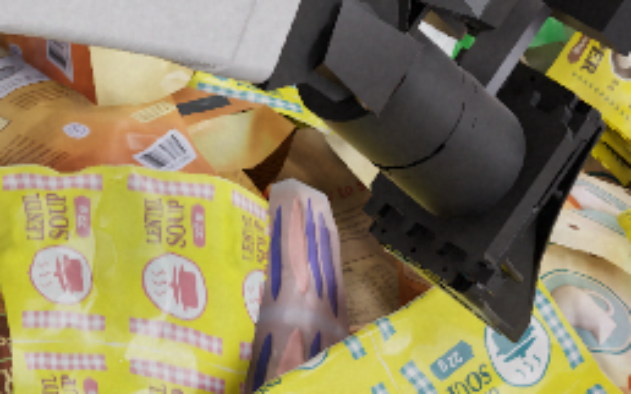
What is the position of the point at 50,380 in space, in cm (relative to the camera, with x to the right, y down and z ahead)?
(-12.4, 8.6, 183.0)

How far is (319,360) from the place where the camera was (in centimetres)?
186.1

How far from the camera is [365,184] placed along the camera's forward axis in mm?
1999

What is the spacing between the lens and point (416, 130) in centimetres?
164.8

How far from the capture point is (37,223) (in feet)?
6.051

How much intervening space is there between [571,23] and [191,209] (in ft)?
0.861

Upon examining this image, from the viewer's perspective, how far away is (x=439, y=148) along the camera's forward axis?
1.665m

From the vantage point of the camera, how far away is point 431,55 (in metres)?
1.645

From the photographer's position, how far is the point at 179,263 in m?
1.874

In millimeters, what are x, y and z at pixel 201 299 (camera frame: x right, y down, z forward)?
(-55, 50, 1883)

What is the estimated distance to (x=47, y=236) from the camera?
1.844m

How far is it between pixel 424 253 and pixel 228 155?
0.310 metres

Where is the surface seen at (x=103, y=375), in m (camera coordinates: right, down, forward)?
(-0.100, 0.084, 1.844)

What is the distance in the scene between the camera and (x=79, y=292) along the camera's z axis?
1844mm
